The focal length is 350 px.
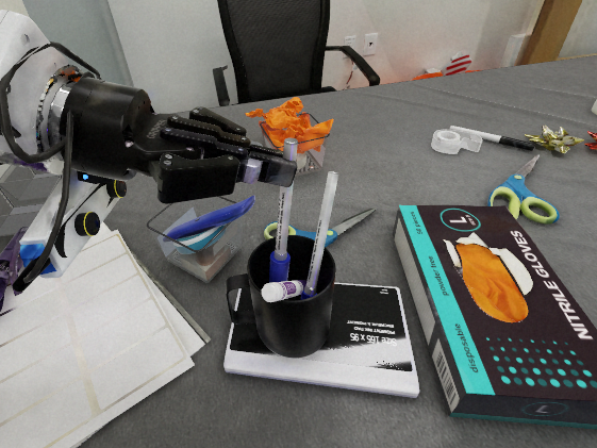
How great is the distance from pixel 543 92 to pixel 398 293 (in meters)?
0.71

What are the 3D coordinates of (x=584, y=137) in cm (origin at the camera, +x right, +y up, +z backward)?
(49.6, 16.4, -74.2)

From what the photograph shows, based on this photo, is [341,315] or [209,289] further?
[209,289]

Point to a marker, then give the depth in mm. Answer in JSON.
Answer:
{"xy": [279, 255], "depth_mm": 334}

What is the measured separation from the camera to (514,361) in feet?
1.18

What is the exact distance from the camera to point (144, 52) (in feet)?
5.78

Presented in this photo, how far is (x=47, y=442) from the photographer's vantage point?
0.32m

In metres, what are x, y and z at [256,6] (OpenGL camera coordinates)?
(-0.182, 0.872, -1.336)

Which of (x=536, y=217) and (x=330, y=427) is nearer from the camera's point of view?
(x=330, y=427)

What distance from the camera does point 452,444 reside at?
0.36 meters

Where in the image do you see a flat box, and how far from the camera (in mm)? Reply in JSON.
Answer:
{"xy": [386, 364], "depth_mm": 393}

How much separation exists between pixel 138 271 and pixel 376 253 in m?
0.34

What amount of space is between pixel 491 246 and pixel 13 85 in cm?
48.1

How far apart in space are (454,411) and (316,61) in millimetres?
1429

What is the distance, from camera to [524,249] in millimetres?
457

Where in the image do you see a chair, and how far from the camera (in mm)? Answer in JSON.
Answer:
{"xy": [256, 30], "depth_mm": 1373}

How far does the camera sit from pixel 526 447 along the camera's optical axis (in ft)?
1.21

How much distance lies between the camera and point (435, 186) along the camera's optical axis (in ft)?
2.09

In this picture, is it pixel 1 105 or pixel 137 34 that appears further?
pixel 137 34

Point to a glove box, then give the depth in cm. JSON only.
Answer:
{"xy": [502, 339], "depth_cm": 37.4}

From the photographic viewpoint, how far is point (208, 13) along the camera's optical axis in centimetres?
171.9

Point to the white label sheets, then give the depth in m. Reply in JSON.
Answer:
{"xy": [73, 350], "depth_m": 0.390}
